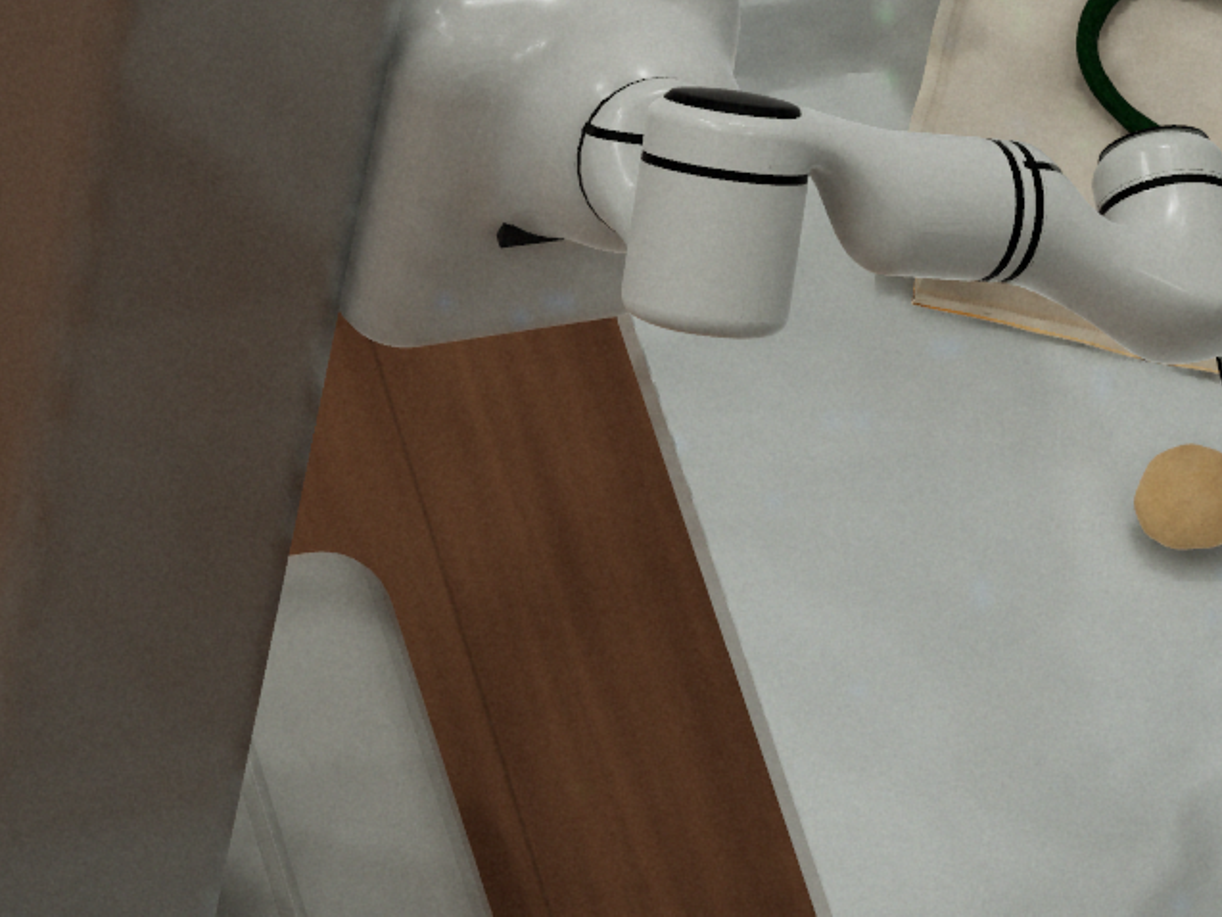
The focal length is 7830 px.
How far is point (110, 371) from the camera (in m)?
3.963
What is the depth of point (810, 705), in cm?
422.2
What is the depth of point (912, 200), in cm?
374.6
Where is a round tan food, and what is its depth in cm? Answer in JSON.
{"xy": [1207, 499], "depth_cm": 429.8}
